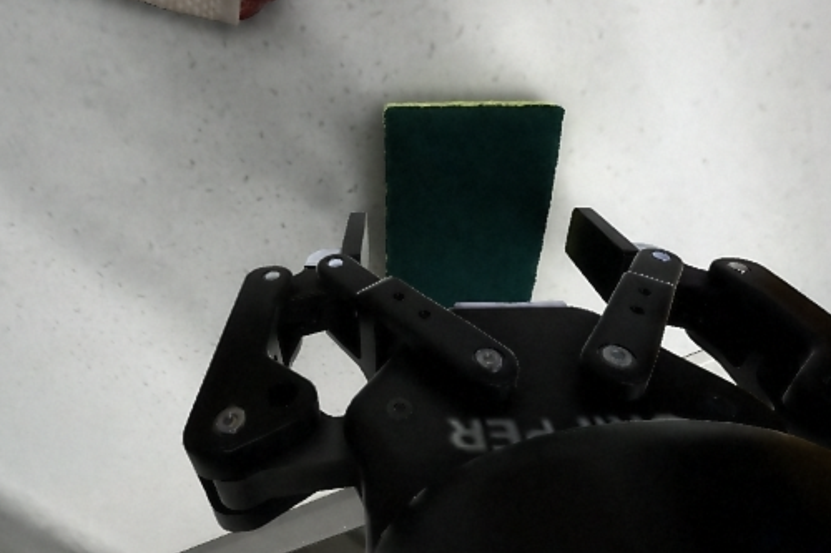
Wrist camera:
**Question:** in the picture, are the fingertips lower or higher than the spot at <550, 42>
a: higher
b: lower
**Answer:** b

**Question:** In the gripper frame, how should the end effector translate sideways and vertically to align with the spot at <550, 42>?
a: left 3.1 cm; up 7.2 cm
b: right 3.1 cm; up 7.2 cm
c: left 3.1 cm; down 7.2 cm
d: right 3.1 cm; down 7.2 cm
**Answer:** b

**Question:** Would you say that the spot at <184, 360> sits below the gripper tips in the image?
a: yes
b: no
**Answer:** a

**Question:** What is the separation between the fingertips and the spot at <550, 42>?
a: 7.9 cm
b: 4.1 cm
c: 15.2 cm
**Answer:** a

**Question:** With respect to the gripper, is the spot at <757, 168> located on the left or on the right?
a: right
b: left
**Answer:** a

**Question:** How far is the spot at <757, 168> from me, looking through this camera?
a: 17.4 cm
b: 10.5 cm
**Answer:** a

